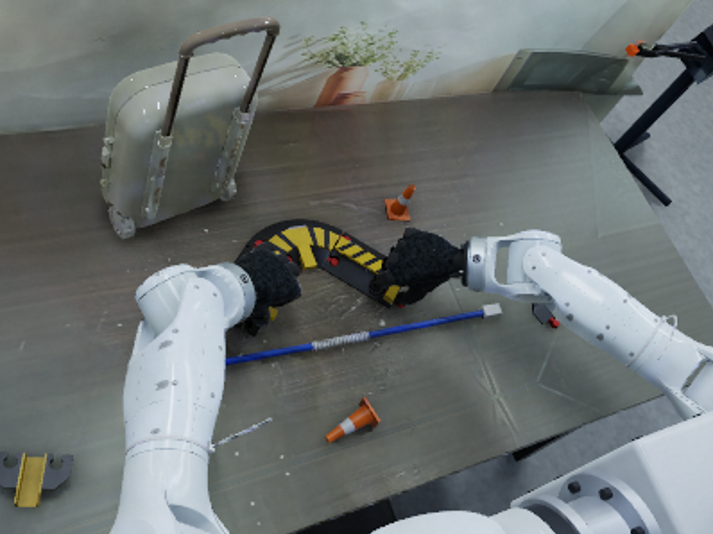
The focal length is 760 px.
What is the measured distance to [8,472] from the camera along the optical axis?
932mm

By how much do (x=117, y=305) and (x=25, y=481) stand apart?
0.869ft

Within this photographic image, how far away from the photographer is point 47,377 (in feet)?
3.357

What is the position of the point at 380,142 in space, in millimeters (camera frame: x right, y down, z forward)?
(46, -235, 1422)

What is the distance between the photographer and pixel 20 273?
1.080 metres

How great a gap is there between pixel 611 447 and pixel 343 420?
51.00 inches

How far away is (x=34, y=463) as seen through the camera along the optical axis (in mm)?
962

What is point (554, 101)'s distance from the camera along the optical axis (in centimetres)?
164.6

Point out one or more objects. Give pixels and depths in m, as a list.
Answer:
- suitcase (210, 115): 0.998 m
- blue cable (344, 339): 1.174 m
- cone (395, 214): 1.339 m
- socket end cap (40, 477): 0.956 m

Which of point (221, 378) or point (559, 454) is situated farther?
point (559, 454)

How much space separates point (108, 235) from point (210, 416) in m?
0.461

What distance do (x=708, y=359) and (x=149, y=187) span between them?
797 millimetres

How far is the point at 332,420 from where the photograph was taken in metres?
1.121

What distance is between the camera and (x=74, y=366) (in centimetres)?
104.1

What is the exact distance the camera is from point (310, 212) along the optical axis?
1292 mm

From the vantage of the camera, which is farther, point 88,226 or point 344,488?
point 88,226

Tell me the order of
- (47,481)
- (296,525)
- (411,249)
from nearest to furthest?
(47,481), (296,525), (411,249)

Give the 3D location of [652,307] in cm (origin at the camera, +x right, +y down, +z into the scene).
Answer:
(56.7, 7.7, 143.5)
